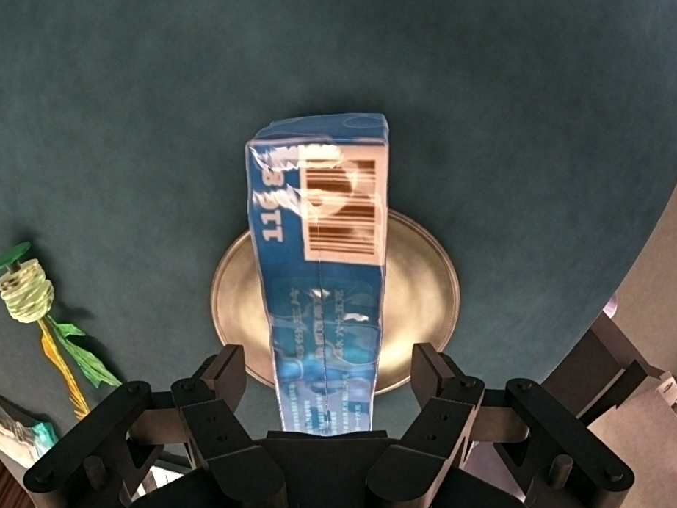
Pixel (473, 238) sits 7 inches from the camera.
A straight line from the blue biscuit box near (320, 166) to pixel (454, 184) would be 4 inches long.
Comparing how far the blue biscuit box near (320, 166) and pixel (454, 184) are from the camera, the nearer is the blue biscuit box near (320, 166).
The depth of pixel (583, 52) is 5 inches.
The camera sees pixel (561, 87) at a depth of 6 inches.
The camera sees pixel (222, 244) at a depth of 7 inches.
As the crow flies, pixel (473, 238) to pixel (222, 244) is 5 inches.
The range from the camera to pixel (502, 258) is 7 inches.
